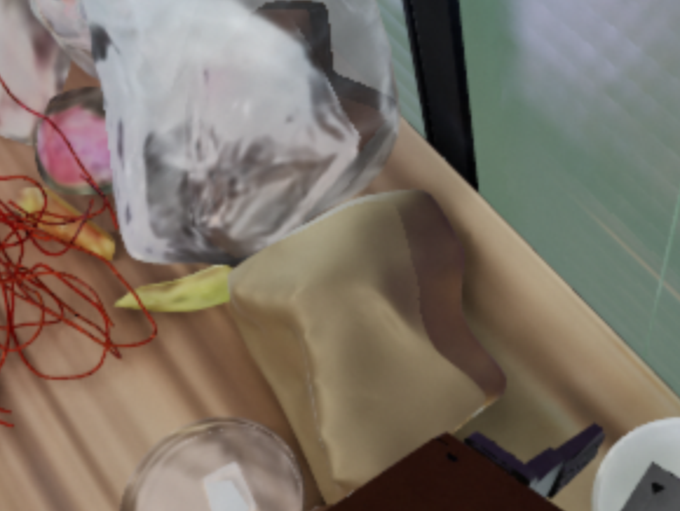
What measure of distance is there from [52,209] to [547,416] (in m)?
0.305

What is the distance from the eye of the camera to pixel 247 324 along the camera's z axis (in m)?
0.487

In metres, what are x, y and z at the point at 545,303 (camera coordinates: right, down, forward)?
(0.108, 0.025, 0.475)

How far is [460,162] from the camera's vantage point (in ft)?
1.976

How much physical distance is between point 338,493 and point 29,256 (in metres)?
0.247

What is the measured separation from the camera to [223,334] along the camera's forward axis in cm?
50.3

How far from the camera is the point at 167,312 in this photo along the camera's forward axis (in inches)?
20.34

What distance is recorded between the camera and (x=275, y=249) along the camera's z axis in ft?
1.527

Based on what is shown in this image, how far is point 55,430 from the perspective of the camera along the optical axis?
492 mm

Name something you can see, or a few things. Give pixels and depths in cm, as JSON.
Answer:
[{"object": "clear plastic bag", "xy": [277, 90], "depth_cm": 47.3}, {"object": "slender yellow-green scrap", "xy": [170, 294], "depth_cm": 51.3}, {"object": "beige bag", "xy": [369, 317], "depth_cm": 42.5}]

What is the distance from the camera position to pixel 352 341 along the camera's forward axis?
421 mm

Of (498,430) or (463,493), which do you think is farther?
(498,430)

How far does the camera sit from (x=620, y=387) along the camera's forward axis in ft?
1.453

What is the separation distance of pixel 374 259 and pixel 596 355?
4.88 inches

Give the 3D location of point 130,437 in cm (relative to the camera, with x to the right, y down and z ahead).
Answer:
(-10.7, 9.4, 48.2)

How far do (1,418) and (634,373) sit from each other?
0.330 m
